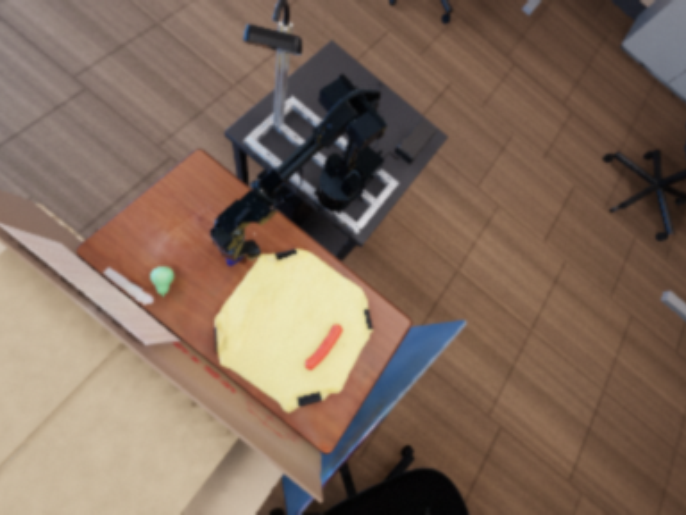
How far do you reckon the yellow cloth @ (297,283) is from the surface at (167,287)?
10.3 in
Say which is nearer to the lens: the surface at (379,508) or the cardboard sheet @ (254,422).
the cardboard sheet @ (254,422)
Is the yellow cloth @ (297,283) further back in the scene than the surface at (481,421)? Reply YES or NO.
NO
Measure how far the surface at (249,79) and the cardboard sheet @ (254,422) are from each other.
67.8 in
Compute the depth of the surface at (427,109) in camera coordinates.
77.5 in
